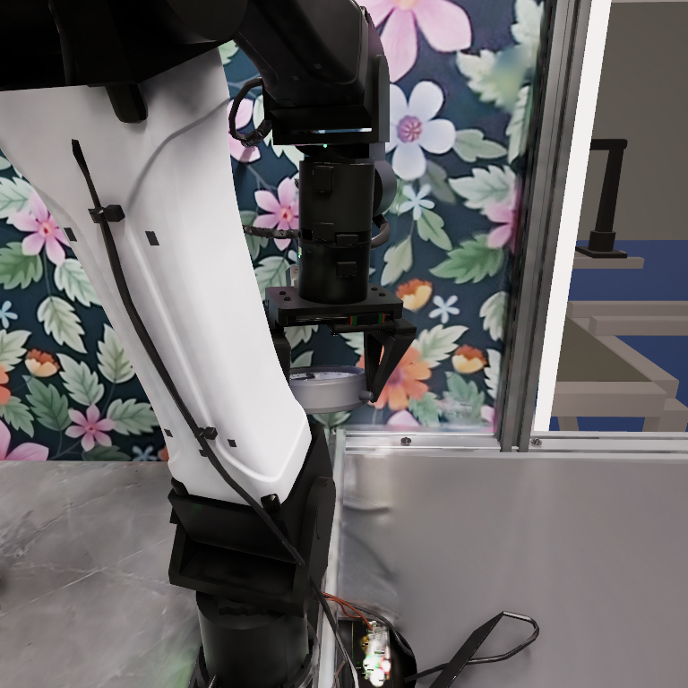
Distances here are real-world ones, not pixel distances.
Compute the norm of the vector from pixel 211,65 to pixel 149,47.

3.5 centimetres.

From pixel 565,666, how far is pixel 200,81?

39.1 centimetres.

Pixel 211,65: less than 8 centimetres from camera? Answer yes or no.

No.

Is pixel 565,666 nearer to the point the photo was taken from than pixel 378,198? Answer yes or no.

Yes.

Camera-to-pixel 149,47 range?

13.3 centimetres.

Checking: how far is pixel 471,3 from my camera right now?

46.7 centimetres.

